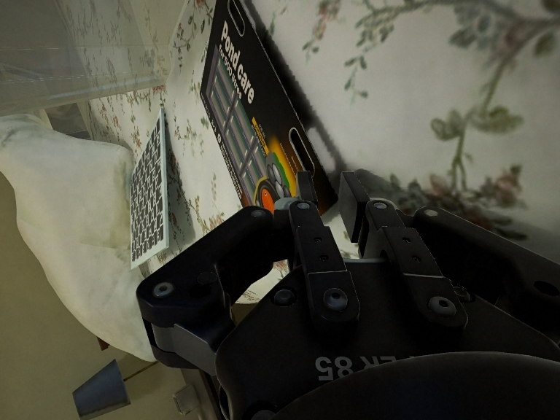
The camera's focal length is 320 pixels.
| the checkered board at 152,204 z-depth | 19.0 inches |
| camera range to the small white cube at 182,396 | 61.3 inches |
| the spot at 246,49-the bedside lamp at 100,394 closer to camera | the spot at 246,49 |
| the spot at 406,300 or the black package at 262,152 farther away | the black package at 262,152 |
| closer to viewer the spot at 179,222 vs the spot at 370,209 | the spot at 370,209 |
